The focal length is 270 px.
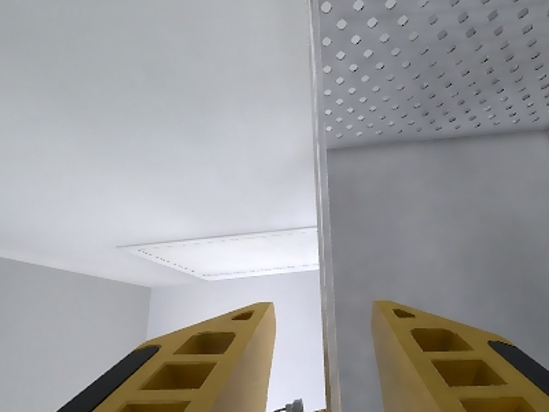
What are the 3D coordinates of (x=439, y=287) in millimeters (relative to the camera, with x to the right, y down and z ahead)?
(180, 87, 247)

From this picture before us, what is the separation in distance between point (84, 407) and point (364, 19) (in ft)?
0.881

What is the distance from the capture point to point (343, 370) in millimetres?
233

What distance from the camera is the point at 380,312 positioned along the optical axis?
72 mm

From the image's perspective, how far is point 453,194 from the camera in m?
0.292

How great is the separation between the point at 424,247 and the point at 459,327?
0.812 ft

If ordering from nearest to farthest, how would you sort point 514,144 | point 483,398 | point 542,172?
point 483,398 → point 542,172 → point 514,144

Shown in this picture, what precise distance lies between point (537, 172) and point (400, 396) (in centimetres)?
39.1

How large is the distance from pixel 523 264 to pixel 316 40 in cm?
30.3

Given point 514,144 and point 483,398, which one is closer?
point 483,398

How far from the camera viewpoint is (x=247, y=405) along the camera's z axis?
62mm

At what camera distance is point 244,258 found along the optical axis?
194.4 cm

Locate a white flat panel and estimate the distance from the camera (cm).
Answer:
(209, 257), 187.1 cm

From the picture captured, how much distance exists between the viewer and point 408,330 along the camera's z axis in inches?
2.34

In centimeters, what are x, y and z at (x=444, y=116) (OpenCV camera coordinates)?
(21.0, -10.5, 29.9)

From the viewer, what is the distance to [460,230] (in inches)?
10.63

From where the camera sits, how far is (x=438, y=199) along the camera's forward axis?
29.3 cm

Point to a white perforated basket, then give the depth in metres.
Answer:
[522,212], 0.264 metres

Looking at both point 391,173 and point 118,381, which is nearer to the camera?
point 118,381
